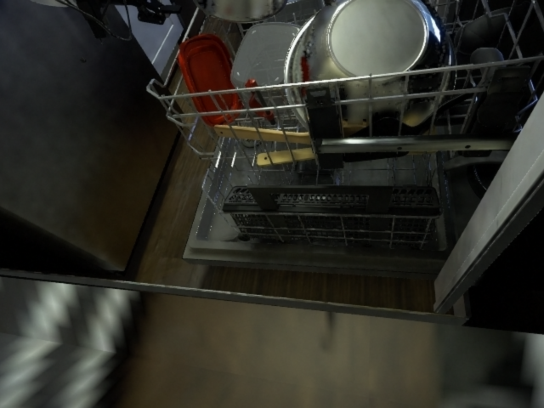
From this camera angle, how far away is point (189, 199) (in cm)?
128.9

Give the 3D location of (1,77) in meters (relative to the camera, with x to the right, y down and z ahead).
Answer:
(-0.612, -0.285, 0.730)

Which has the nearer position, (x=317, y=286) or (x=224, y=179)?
(x=317, y=286)

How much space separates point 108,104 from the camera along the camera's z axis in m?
1.027

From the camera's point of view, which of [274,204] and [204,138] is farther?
[204,138]

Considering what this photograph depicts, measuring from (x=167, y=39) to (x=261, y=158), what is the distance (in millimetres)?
1378

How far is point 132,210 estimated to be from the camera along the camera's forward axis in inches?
44.45

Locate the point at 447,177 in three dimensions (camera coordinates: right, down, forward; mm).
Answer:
(498, -76, 893)

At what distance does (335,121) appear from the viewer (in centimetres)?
45.2

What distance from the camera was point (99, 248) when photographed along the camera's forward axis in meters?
0.991

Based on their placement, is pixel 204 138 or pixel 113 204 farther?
pixel 204 138

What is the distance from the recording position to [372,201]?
590mm

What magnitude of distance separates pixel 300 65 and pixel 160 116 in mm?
935

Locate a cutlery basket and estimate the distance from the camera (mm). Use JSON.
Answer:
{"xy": [263, 194], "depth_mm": 632}

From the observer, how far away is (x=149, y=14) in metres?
0.744

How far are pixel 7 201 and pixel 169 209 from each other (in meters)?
0.580

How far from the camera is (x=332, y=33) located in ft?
1.488

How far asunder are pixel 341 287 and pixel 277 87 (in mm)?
709
